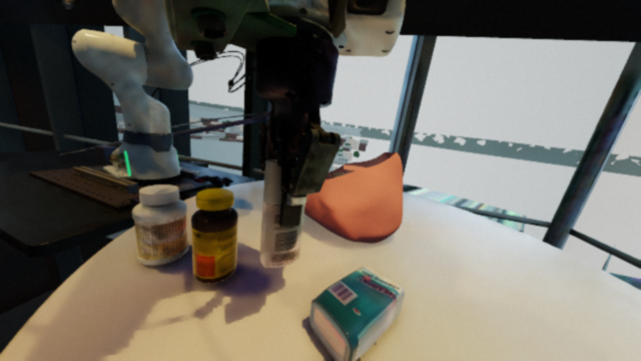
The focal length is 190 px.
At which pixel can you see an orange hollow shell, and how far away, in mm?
[362,204], 331 mm

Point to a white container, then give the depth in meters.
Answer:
(275, 239), 0.207 meters

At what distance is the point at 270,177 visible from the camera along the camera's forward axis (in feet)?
0.631

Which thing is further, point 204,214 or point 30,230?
point 30,230

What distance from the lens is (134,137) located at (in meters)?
0.569

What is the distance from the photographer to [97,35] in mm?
477

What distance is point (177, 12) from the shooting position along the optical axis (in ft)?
0.373

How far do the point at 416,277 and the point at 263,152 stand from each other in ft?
0.938

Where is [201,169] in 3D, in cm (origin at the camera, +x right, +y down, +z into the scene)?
(-55.5, -4.9, 90.7)

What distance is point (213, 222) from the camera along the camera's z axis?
213 mm

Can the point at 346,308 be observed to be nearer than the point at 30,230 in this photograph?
Yes

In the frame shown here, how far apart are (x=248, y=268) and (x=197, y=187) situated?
0.509 m

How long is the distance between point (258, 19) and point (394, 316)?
288 mm

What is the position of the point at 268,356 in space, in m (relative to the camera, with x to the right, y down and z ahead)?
(-0.045, 0.153, 0.169)

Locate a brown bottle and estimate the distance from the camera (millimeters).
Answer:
(222, 258), 228 millimeters

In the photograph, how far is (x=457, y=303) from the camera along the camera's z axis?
0.256 m

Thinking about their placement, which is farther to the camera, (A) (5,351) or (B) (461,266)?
(B) (461,266)

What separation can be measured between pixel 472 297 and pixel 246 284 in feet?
1.002

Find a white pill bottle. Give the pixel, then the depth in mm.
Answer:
[163,222], 237 mm

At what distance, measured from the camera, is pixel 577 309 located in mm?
275

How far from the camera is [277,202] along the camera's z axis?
198 millimetres
